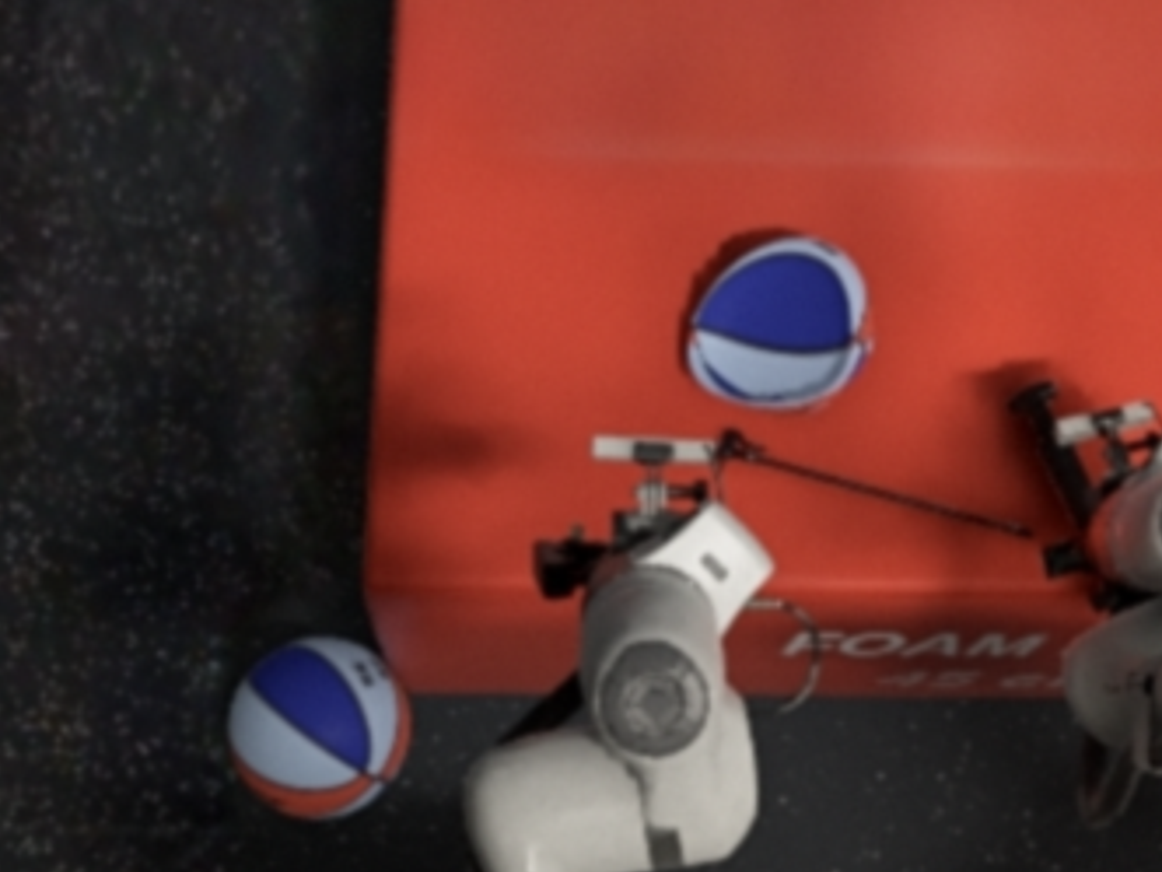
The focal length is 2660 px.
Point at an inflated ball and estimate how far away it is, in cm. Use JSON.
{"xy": [327, 709], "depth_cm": 254.5}
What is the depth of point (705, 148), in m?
2.495
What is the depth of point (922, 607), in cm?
239.7
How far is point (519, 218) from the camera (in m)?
2.457
